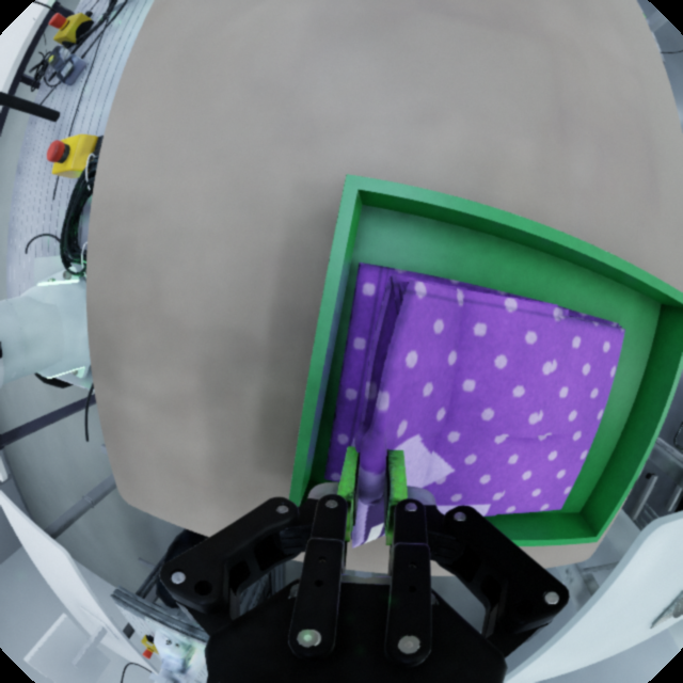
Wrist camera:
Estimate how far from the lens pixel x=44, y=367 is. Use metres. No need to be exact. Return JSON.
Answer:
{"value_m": 0.30}
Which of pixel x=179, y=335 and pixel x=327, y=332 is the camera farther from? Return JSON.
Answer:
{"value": "pixel x=179, y=335"}
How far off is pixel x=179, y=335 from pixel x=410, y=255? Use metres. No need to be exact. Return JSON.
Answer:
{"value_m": 0.19}
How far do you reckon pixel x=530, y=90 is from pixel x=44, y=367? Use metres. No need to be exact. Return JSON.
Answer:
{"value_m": 0.63}
